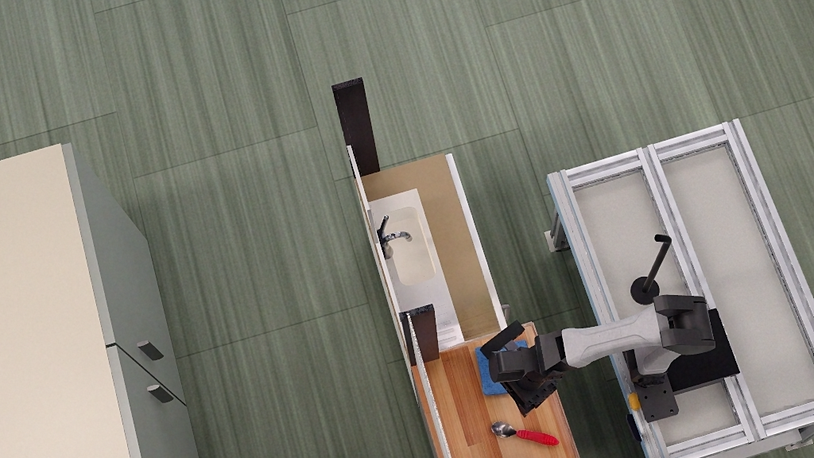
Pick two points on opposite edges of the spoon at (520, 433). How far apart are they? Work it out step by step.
Actual size ≈ 13.5 cm
Edges: (491, 426), (557, 444)
Size in pixels = √((557 - 491)² + (444 - 426)²) = 68 px
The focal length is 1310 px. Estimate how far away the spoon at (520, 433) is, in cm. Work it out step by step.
Distance = focal length · actual size / size in pixels = 1310 · 13.5 / 68 = 260.1 cm
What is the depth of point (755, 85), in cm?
340.0
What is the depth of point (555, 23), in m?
3.483
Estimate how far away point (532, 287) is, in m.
3.260
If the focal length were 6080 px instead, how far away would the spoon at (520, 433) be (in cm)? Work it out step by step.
Distance = focal length · actual size / size in pixels = 6080 · 13.5 / 68 = 1207.1 cm
